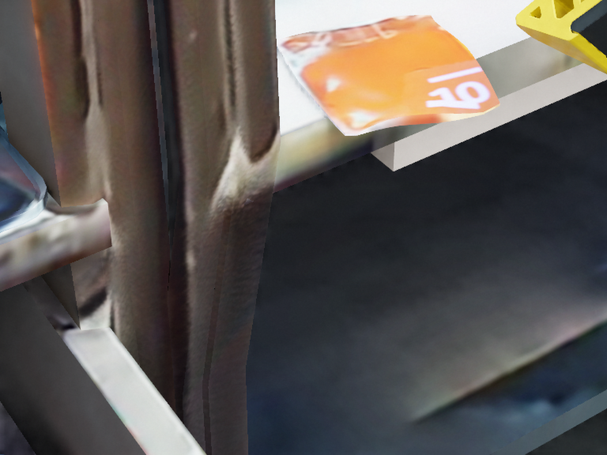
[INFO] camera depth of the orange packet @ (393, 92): 58.2 cm.
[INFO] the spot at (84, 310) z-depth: 56.6 cm.
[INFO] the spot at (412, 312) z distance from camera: 95.1 cm.
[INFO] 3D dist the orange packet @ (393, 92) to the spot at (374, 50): 3.2 cm.
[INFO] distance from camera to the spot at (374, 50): 60.6 cm.
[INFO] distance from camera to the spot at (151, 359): 59.9 cm.
